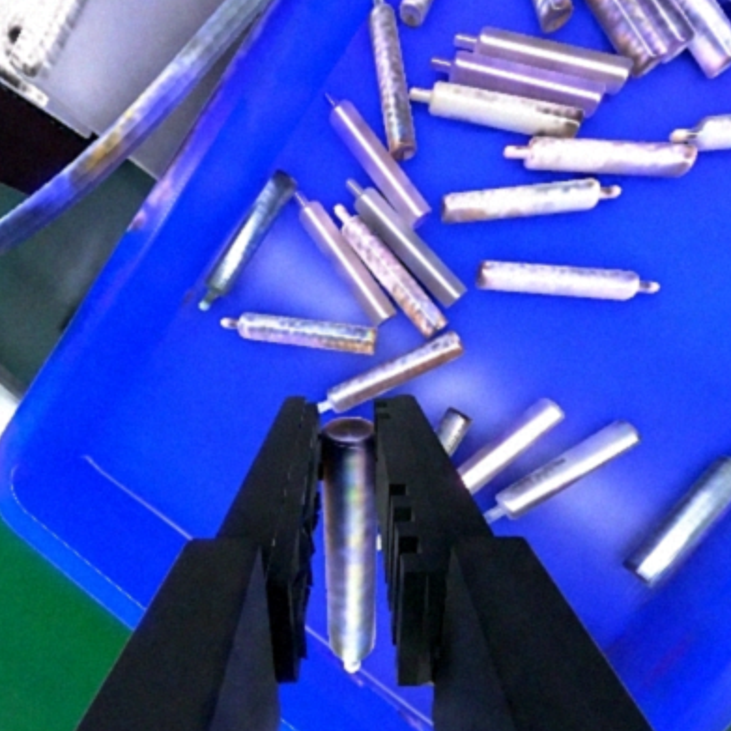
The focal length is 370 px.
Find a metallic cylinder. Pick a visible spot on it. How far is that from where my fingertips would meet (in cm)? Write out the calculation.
Where the fingertips would meet: at (350, 437), depth ≈ 6.9 cm
Metallic cylinder: at (343, 501), depth ≈ 6.6 cm
Ahead = object depth − fingertip depth = 6.6 − 6.9 = -0.3 cm
Right of the fingertips ≈ -0.1 cm
Down from the fingertips ≈ 1.1 cm
Distance = √(ahead² + right² + down²) = √((-0.3)² + (-0.1)² + 1.1²) = 1.1 cm
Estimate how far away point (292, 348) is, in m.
0.159
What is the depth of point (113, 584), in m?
0.142
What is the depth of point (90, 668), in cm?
18.7
